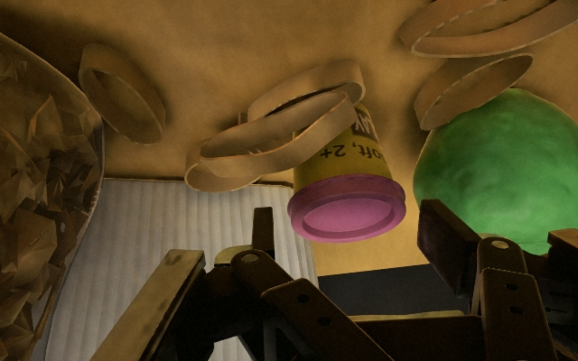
Question: gripper pushed 3 centimeters where it points... still short of the spot at column 358, row 45?
Answer: no

Question: gripper pushed 4.1 centimeters where it points... still short of the spot at column 475, row 117?
Answer: no

Question: gripper pushed 3 centimeters where it points... still short of the spot at column 334, row 215?
Answer: no

Question: Does the ray from the fingers go within 4 centimeters of the spot at column 358, row 45?
Answer: no

Question: Up or down in my own frame, to aim at the spot at column 475, row 117?
Answer: up

Question: I need to center on the spot at column 475, row 117. Shift left or right?
Answer: right

